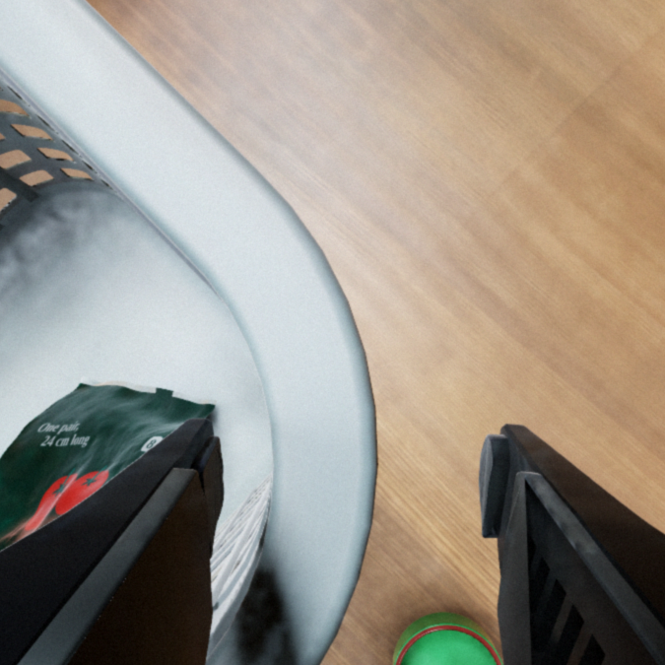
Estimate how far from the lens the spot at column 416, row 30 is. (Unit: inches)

15.6

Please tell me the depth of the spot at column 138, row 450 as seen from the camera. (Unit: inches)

13.3

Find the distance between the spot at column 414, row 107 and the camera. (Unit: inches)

15.4

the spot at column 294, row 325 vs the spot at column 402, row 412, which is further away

spot at column 402, row 412

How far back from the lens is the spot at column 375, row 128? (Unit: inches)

15.5

